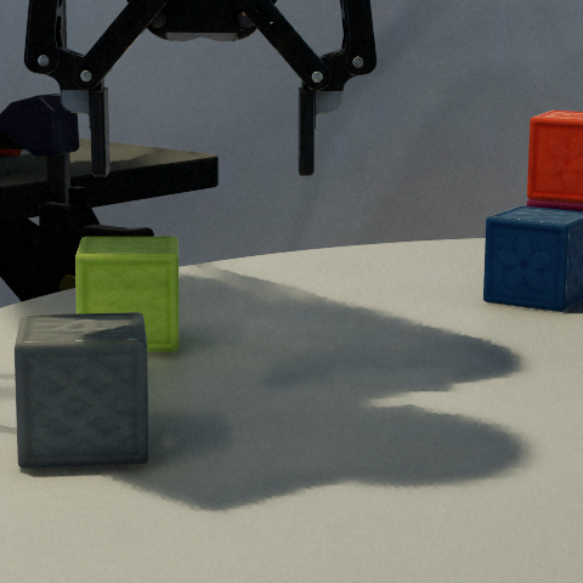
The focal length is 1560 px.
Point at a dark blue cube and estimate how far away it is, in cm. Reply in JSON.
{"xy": [522, 264], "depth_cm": 94.9}
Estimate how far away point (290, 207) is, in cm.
208.2
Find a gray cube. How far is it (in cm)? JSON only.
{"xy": [80, 374], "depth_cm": 64.1}
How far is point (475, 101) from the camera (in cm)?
188.7
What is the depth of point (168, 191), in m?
1.214
